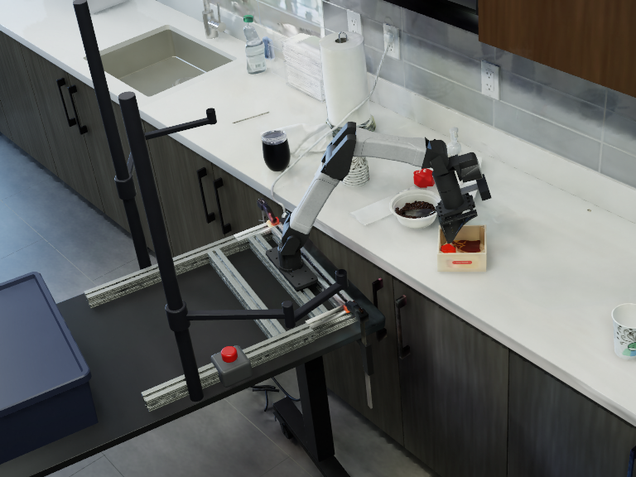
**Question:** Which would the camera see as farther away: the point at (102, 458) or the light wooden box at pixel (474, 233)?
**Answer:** the point at (102, 458)

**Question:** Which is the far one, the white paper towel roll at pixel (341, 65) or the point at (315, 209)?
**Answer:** the white paper towel roll at pixel (341, 65)

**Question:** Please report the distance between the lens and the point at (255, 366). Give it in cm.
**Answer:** 256 centimetres

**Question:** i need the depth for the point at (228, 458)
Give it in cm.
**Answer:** 341 centimetres

